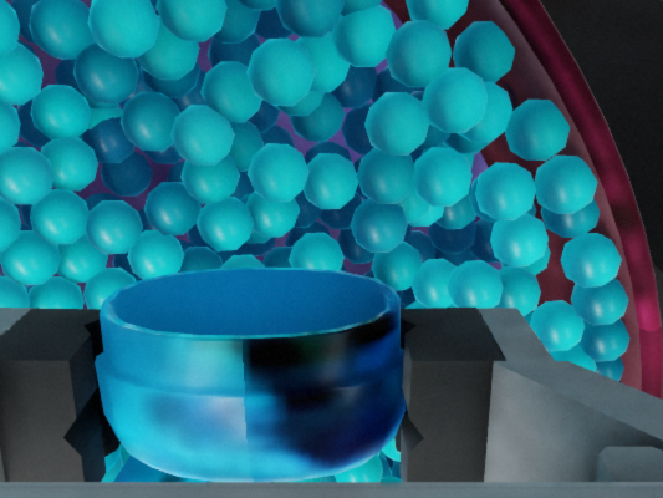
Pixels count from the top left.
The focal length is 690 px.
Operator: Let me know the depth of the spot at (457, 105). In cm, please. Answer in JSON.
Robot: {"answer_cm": 10}
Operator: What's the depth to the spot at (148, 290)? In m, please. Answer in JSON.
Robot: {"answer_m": 0.08}
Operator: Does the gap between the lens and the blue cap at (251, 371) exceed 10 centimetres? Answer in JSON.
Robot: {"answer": false}
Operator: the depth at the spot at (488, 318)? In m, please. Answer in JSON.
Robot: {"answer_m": 0.08}
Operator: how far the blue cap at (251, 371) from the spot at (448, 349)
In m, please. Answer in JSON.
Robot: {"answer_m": 0.02}
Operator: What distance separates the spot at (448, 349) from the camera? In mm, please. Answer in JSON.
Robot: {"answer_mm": 71}
